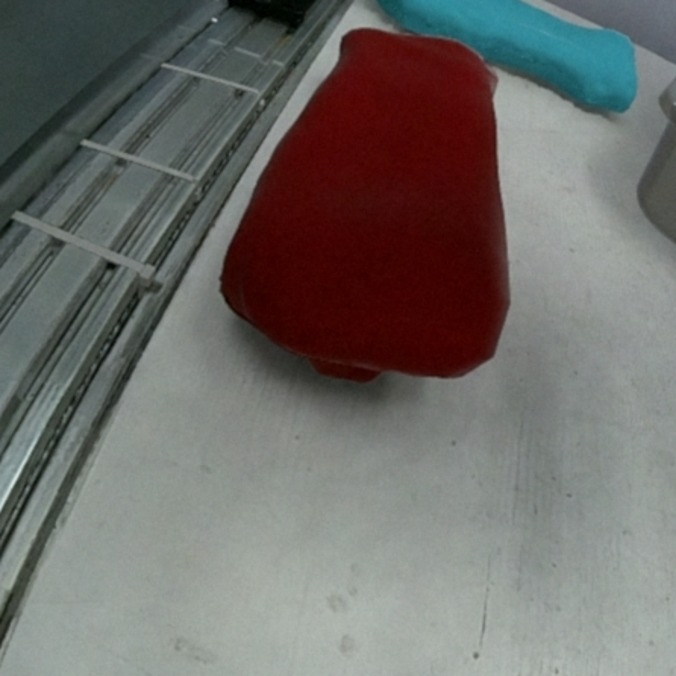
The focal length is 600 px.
Operator: Not the pixel distance, the real one: how far is the surface at 285,225 from the surface at 419,146 (cm)? Roughly is fine.
Robot: Measured point to point, the surface at 285,225 and the surface at 419,146 are 9 cm apart.
Operator: Estimate the distance from the camera to the surface at 419,146. In cm, please. Roughly is fine.
Robot: Measured from the camera, the surface at 419,146 is 26 cm away.
Operator: Find the distance between the surface at 285,225 and the camera. In cm, please. Roughly is fine.
Robot: The surface at 285,225 sits 21 cm from the camera.
Operator: Find the depth of the surface at 423,363. In cm, please. Roughly is fine.
Robot: The surface at 423,363 appears at a camera distance of 19 cm.
Operator: how far the surface at 338,481 from the surface at 366,408
In cm, please. Roughly is fine.
Robot: The straight-line distance between the surface at 338,481 and the surface at 366,408 is 4 cm.
Operator: Under 50 cm from the camera, the surface at 338,481?
Robot: yes
Operator: Calculate the distance from the surface at 172,460 to the surface at 423,363. In cm, please. Roughly is fine.
Robot: The direct distance between the surface at 172,460 and the surface at 423,363 works out to 10 cm.
